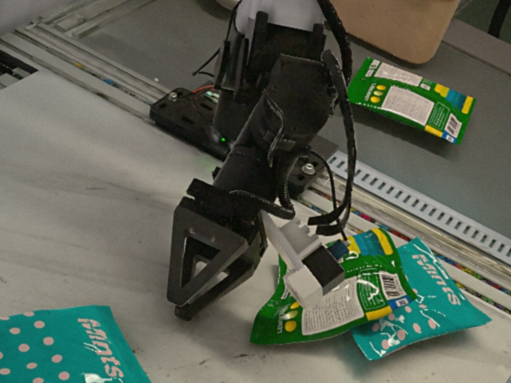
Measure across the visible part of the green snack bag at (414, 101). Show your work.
True size ~ 15.6 cm
Opposite edges: (354, 77), (467, 122)
Size in the image = sqrt((467 - 354)**2 + (122 - 77)**2) = 122 px
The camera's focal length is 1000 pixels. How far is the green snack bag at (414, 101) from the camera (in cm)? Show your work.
Depth = focal length * true size / size in the image = 1000 * 15.6 / 122 = 127.9 cm
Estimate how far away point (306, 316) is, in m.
0.91
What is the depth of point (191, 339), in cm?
89.0
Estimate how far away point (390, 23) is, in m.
1.37
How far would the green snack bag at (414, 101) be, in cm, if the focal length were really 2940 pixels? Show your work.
Depth = focal length * true size / size in the image = 2940 * 15.6 / 122 = 375.9 cm
